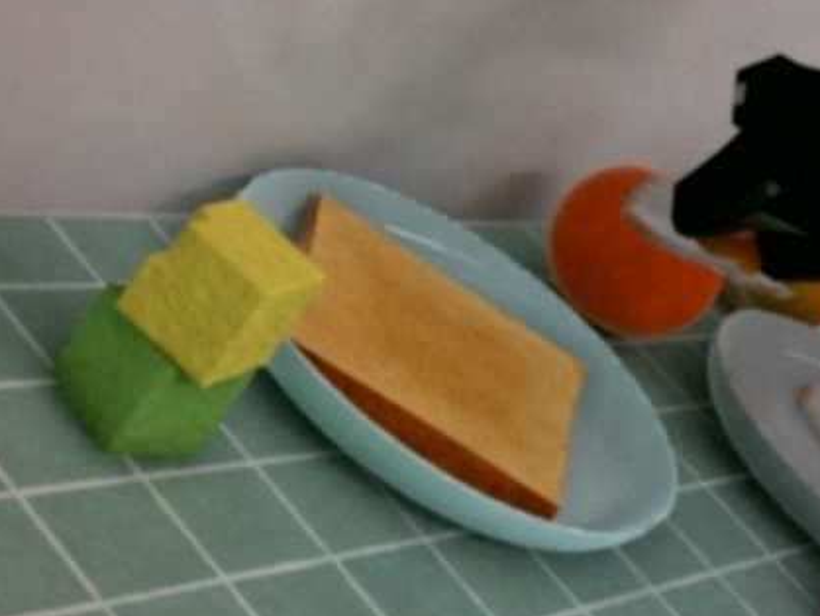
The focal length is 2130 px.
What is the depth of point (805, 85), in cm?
67.5
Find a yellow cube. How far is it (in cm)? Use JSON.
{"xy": [236, 307], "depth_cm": 56.8}
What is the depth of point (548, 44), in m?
0.825
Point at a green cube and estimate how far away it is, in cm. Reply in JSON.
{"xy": [126, 365], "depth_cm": 58.4}
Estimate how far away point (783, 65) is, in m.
0.661
